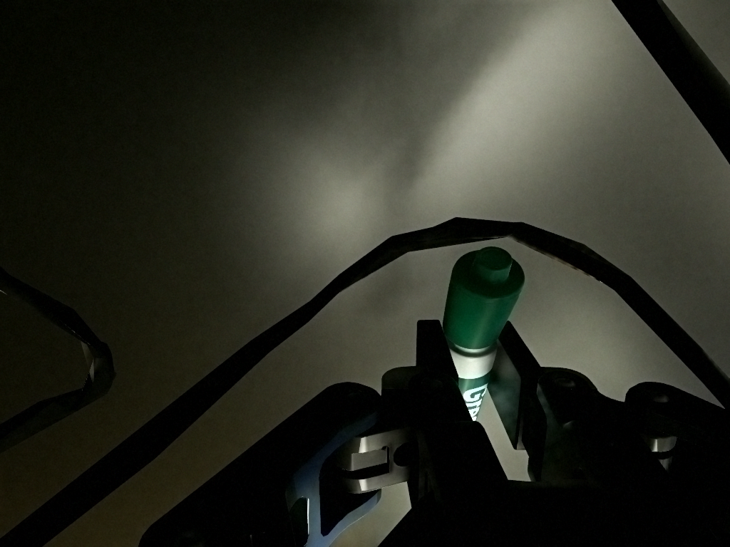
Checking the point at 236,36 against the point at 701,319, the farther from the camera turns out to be the point at 701,319.
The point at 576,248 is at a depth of 9 cm.
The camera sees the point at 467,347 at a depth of 15 cm.
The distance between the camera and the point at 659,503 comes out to 8 cm.
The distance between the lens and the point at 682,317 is 27 cm.
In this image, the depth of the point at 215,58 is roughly 18 cm.
